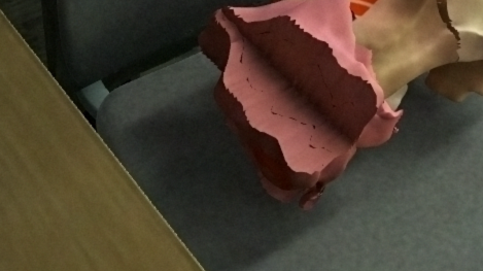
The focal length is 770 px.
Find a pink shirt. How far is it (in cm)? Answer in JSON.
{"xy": [279, 111], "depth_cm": 65.5}
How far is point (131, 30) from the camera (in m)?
0.885
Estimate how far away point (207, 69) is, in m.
0.849
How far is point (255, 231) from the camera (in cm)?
69.0
